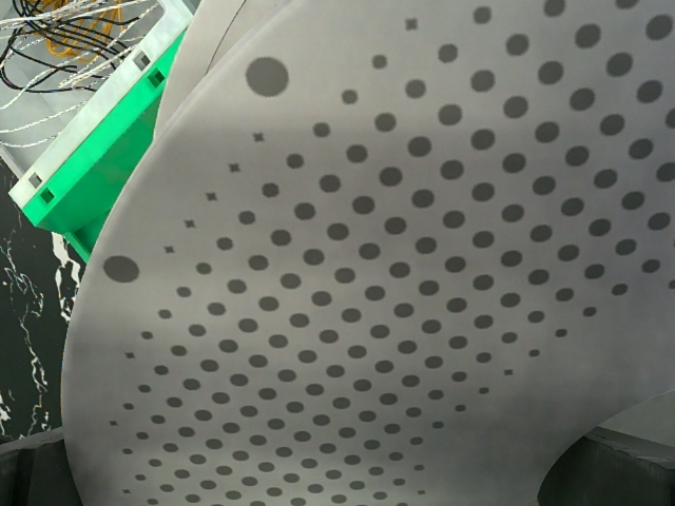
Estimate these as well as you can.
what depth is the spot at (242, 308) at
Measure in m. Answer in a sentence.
The spot at (242, 308) is at a depth of 0.088 metres.

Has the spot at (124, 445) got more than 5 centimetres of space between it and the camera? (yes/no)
Yes

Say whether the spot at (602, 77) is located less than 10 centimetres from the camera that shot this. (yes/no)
Yes

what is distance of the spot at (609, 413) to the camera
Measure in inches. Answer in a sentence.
The camera sees the spot at (609, 413) at a depth of 4.0 inches.

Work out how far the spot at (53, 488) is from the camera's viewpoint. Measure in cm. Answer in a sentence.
The distance from the camera to the spot at (53, 488) is 10.3 centimetres.

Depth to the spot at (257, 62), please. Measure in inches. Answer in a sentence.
From the viewpoint of this photo, the spot at (257, 62) is 2.7 inches away.

